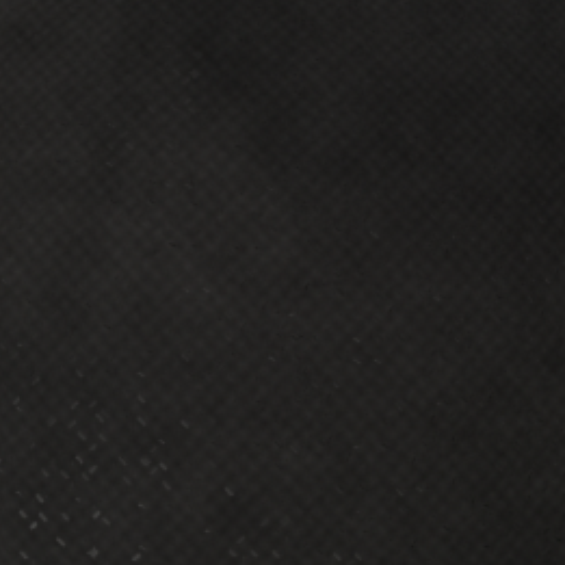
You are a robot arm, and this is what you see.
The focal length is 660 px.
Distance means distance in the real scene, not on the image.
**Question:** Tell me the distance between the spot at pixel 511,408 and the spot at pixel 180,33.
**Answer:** They're about 30.0 cm apart.

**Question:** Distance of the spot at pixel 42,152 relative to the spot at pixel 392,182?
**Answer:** It's about 20.8 cm.

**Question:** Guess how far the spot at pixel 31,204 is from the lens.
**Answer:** Maybe 36.4 cm.

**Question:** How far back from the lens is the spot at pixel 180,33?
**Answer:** Estimated at 38.8 cm.

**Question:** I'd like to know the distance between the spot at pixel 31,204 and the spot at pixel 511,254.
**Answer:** Close to 28.3 cm.

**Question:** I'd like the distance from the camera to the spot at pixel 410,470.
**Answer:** Maybe 35.5 cm.

